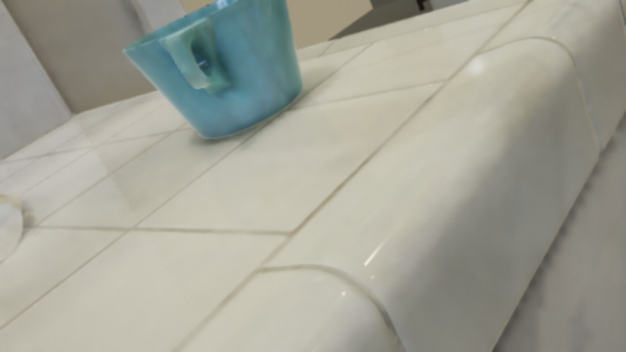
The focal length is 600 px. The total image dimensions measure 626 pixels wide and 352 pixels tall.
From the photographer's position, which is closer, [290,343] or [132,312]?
[290,343]

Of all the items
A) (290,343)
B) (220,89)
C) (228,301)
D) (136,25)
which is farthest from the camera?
(136,25)

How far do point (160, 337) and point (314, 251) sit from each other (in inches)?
1.93

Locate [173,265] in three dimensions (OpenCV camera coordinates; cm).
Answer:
(-4.8, 3.1, 20.9)

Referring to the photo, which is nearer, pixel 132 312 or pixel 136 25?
pixel 132 312

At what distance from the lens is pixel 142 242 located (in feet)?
0.797

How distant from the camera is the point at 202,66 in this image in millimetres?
301

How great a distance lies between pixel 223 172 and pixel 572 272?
6.41 inches

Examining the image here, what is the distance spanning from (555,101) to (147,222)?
0.176 m

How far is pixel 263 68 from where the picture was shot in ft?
1.044

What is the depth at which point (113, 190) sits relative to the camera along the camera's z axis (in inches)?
13.35

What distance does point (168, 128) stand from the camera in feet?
1.406

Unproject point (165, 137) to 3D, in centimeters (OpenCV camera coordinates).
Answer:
(-9.9, -2.6, 40.8)

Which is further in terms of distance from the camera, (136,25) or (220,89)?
(136,25)

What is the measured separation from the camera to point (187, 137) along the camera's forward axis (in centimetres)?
37.8

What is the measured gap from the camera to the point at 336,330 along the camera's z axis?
0.146 meters

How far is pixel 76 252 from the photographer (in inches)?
10.55

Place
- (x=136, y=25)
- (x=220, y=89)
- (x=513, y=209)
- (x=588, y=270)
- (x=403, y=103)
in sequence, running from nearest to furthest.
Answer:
(x=513, y=209) < (x=403, y=103) < (x=588, y=270) < (x=220, y=89) < (x=136, y=25)

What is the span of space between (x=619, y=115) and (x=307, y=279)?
0.668 feet

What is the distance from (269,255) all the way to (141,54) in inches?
6.68

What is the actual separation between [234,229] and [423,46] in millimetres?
168

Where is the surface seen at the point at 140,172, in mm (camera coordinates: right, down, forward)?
(-100, -2, 349)

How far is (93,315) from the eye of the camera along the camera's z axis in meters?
0.201
